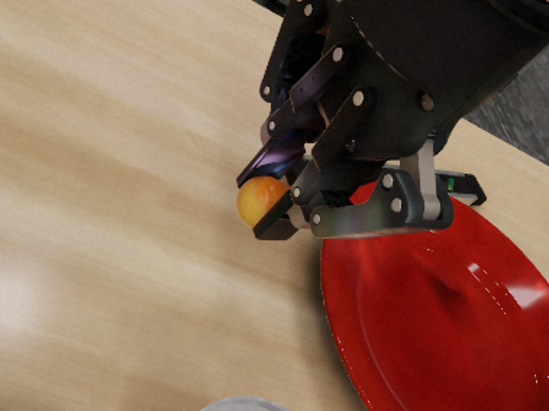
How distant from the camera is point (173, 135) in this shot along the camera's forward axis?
17.83 inches

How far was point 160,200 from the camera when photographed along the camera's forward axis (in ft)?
1.351

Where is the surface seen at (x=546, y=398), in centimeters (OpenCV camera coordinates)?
(20.6, 14.6, 49.1)

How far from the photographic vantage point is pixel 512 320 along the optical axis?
1.743ft

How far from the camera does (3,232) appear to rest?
13.38 inches

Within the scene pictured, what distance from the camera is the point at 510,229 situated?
63.4 cm

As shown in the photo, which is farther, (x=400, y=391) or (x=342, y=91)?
(x=400, y=391)

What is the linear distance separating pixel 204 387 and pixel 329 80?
18.1 centimetres

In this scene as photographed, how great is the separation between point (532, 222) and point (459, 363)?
0.257 m

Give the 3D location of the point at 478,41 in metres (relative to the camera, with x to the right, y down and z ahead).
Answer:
(0.069, -0.055, 0.216)

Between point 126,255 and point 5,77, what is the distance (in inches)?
5.54

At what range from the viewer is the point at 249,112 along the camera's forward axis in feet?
1.696

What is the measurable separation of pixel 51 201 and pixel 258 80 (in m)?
0.240

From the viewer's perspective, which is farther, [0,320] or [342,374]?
[342,374]

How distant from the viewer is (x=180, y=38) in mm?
524

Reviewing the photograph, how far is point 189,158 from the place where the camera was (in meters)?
0.448

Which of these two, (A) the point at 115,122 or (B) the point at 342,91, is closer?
(B) the point at 342,91
